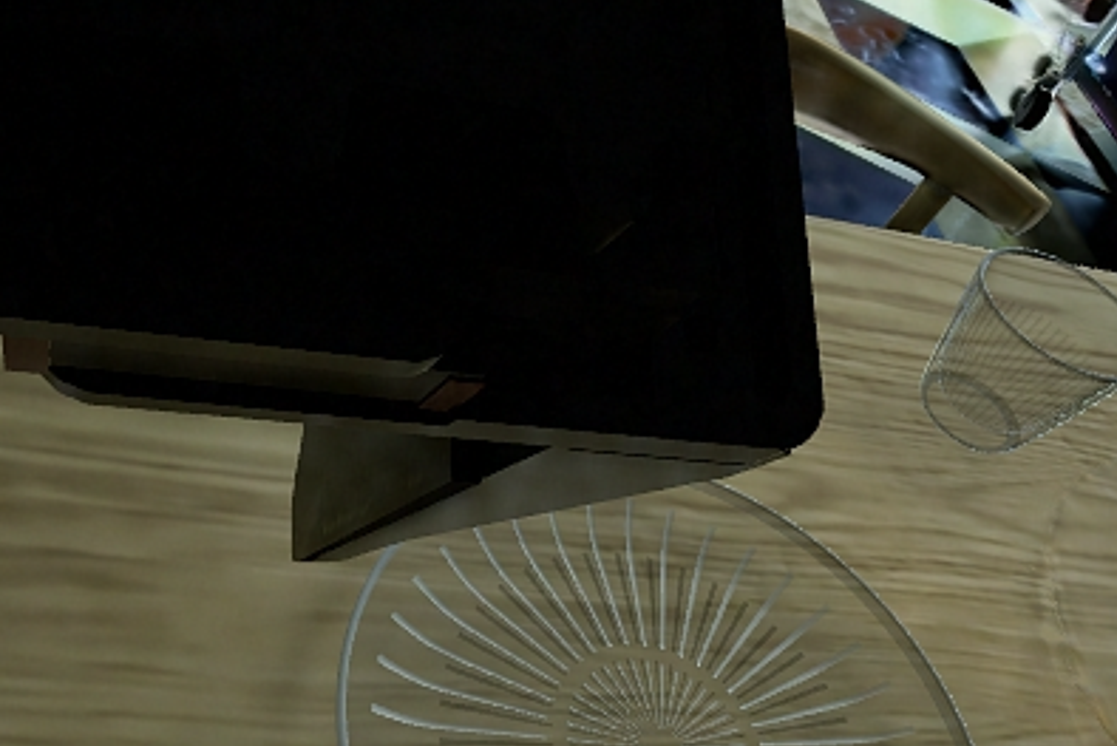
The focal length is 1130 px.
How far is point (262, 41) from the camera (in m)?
0.065
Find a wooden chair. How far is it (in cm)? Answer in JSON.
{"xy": [837, 106], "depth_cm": 82.0}
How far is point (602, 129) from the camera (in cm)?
7.1
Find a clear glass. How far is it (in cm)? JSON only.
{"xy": [1002, 358], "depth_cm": 53.0}
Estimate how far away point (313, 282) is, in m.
0.067
